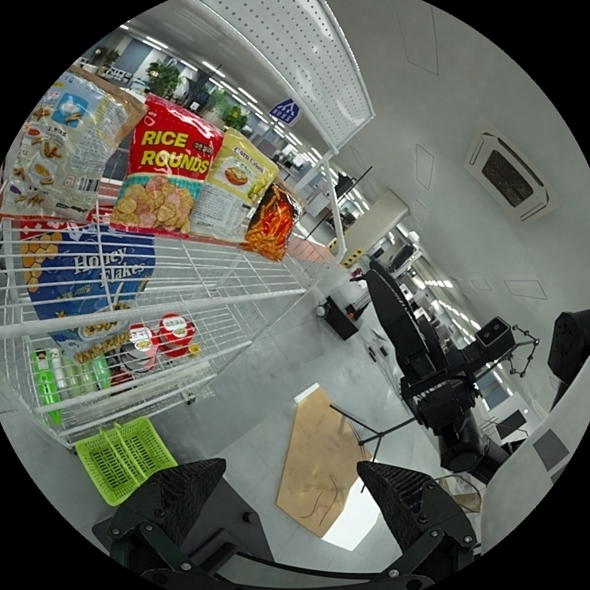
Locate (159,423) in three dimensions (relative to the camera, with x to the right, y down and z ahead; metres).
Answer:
(-0.646, 0.613, 0.796)

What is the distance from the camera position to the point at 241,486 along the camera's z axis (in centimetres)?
82.0

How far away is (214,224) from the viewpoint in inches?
16.35

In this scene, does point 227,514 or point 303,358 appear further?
point 303,358

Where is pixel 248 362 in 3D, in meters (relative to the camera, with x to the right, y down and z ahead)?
(-0.336, 0.480, 1.511)

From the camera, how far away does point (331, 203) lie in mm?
567

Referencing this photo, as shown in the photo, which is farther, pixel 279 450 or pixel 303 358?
pixel 303 358

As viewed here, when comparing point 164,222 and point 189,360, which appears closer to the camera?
point 164,222

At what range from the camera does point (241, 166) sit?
1.223ft

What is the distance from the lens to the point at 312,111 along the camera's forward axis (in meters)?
0.389

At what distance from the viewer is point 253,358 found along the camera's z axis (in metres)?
1.575

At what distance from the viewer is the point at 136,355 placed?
516 millimetres

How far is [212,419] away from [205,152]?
120.3 centimetres

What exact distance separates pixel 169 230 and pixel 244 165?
19.2cm

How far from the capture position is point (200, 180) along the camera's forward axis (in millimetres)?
326

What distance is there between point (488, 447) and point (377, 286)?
1.145 feet

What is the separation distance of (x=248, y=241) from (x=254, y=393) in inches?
45.81
